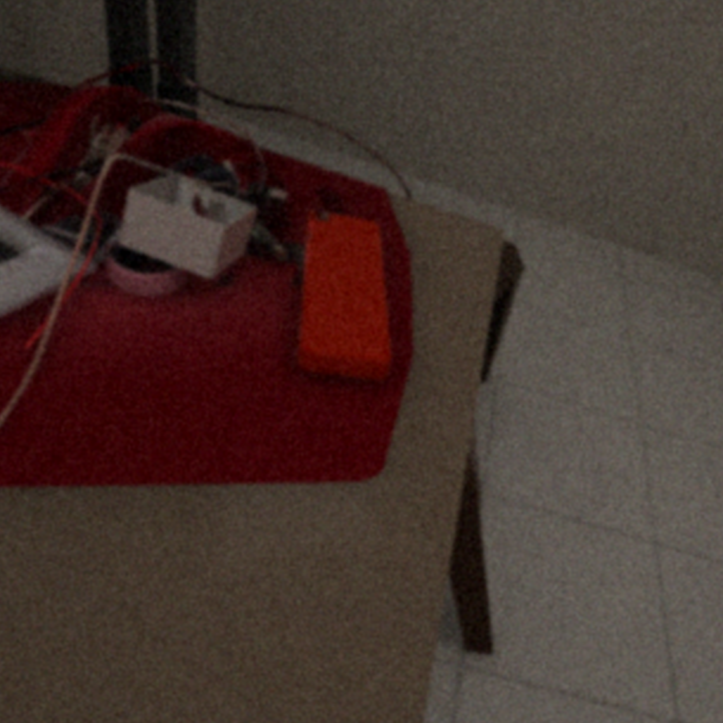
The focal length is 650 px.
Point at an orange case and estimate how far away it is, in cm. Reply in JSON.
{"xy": [349, 328], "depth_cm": 54.5}
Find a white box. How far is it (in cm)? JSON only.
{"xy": [171, 209], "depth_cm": 51.3}
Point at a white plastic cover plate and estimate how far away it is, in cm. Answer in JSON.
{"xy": [41, 254], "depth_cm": 51.5}
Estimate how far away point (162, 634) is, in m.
0.36
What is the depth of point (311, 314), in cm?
54.5
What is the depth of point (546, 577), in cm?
144.8
